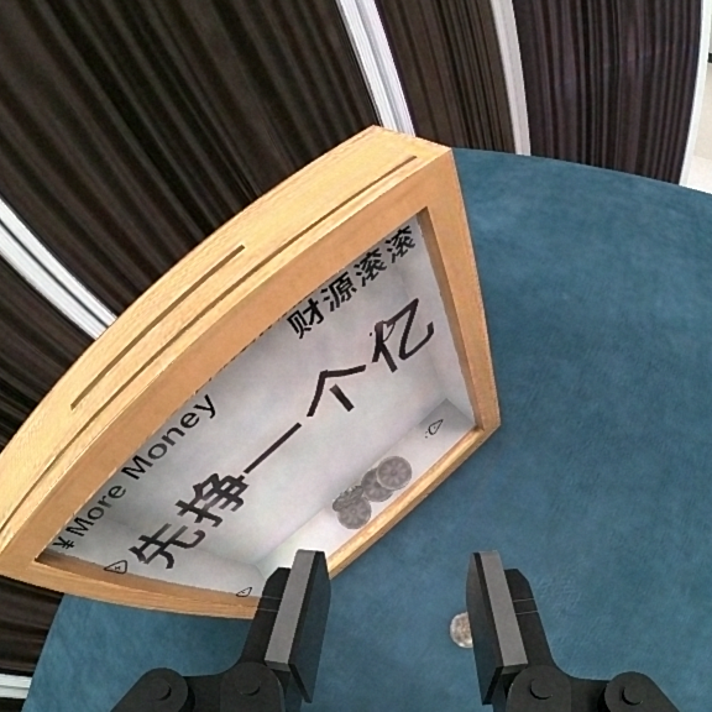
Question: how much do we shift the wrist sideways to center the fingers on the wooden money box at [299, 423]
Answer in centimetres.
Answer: Approximately 4 centimetres left.

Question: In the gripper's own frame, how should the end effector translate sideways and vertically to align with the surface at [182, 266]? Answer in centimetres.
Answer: Move 7 centimetres left and 8 centimetres up.

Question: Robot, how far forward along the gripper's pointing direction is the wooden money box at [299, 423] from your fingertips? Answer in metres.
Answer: 0.07 metres from the fingertips.

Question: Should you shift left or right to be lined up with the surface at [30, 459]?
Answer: Left, that's it.

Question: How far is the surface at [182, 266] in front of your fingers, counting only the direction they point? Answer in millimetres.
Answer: Something like 57 millimetres.

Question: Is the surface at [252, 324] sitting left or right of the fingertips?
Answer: Left.

